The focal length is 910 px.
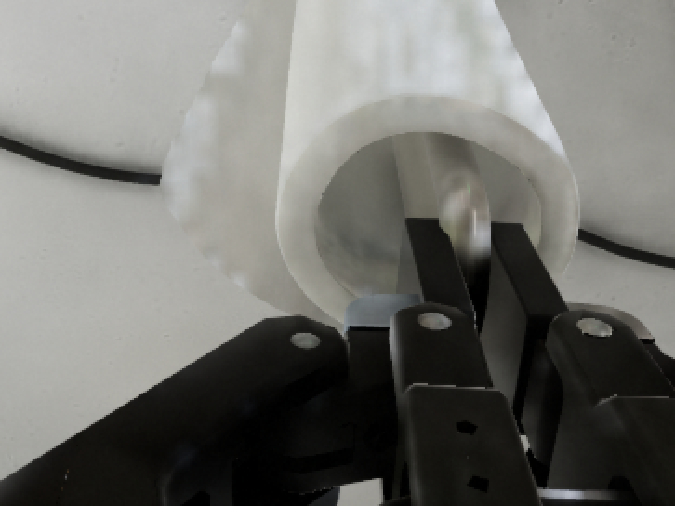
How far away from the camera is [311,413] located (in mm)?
118

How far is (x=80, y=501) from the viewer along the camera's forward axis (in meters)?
0.089

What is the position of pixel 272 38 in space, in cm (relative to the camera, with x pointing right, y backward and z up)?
(-2.3, -30.3, 7.2)

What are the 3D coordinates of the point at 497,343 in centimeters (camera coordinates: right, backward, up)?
(2.6, -15.3, -1.5)

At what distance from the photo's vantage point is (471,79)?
0.170m

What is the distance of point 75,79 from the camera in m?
0.476

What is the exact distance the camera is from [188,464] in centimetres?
9.9

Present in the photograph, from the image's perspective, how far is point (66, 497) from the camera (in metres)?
0.089

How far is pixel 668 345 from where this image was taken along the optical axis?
58.9 centimetres

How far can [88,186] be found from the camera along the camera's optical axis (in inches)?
20.14

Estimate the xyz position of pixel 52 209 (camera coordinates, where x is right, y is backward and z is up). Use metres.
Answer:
(-0.167, -0.519, 0.026)

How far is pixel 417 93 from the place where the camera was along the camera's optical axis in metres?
0.161
